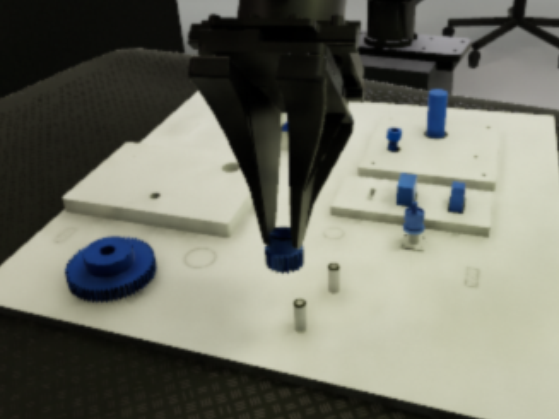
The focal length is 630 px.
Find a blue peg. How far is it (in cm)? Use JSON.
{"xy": [440, 110], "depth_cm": 56.2}
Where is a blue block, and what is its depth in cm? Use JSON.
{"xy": [407, 194], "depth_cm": 47.3}
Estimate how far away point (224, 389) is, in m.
0.356
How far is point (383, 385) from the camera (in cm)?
34.0
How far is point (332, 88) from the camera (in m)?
0.299
